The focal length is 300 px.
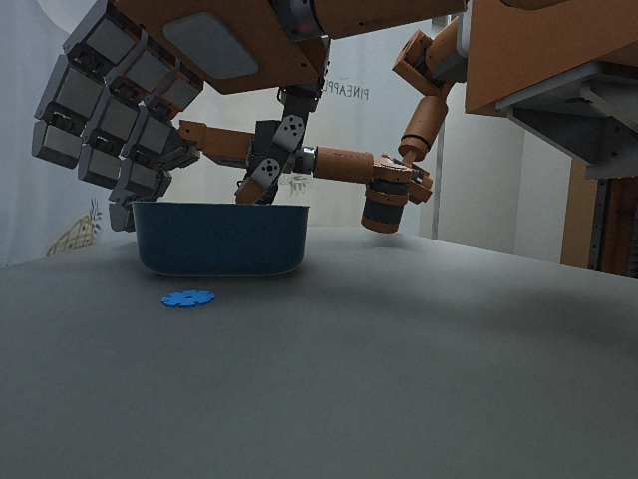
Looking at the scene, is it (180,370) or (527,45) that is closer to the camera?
(180,370)

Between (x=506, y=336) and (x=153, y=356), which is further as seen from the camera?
(x=506, y=336)

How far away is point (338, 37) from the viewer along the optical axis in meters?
0.217

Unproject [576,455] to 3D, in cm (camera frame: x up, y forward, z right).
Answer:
(-5.8, 8.1, 6.9)

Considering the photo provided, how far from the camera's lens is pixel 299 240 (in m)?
0.276

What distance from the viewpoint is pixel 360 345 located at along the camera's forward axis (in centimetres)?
14.2

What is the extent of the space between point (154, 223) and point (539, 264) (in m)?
0.421

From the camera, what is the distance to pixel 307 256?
38.5 centimetres

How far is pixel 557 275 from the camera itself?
30.8cm

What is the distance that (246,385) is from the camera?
0.109m

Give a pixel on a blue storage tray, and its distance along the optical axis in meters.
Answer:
(194, 225), 0.245 meters

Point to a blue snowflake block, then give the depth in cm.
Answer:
(190, 299), 19.5 cm

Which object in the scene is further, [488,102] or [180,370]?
[488,102]

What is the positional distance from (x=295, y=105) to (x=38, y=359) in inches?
10.62

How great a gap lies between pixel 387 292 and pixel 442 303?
0.040 metres

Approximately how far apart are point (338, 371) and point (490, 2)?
677 mm

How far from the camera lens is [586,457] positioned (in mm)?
81

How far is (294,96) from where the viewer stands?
0.301 metres

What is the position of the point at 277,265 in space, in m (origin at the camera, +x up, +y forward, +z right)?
(-0.023, 0.263, -0.036)
